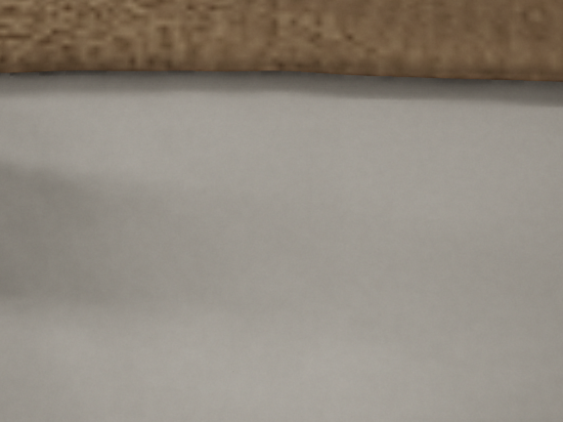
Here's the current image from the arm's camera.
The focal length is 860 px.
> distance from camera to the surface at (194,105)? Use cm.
About 20.7 cm
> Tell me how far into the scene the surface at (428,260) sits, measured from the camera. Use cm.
About 19.4 cm
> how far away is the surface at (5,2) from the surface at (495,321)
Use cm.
About 13.8 cm
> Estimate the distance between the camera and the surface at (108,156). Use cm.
About 20.3 cm
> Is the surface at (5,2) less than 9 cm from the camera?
No
